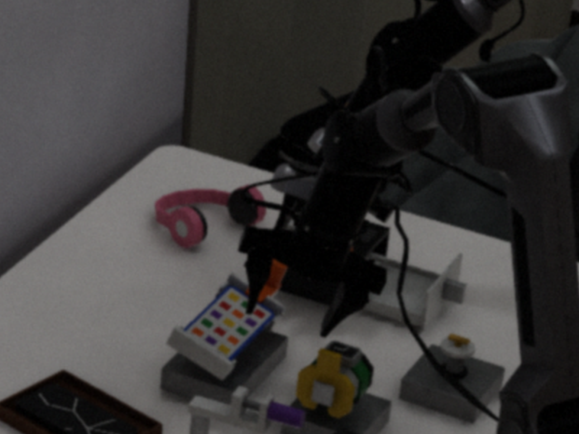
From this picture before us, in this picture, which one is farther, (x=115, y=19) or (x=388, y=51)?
(x=115, y=19)

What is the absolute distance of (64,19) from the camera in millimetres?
2685

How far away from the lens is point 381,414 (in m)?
2.41

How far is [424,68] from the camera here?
8.207ft

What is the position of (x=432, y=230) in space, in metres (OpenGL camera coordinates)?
(0.167, -0.016, -2.821)

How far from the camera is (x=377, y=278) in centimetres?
231.2

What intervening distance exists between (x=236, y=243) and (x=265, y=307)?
257 mm

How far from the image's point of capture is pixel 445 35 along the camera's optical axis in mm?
2471

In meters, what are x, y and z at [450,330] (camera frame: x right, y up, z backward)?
(0.176, -0.124, -2.619)

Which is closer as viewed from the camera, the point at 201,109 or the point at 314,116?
the point at 201,109

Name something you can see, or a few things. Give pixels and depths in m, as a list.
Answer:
- headphones (194, 230): 2.698 m
- phone (77, 413): 2.377 m

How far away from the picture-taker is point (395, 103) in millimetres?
2125

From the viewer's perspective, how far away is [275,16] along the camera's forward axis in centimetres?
356.3

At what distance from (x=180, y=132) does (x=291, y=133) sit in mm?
615

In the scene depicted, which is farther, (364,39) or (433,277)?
(364,39)

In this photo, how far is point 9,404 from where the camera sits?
2388 mm

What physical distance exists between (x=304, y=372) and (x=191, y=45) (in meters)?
0.79

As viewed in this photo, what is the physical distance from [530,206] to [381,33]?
0.60 meters
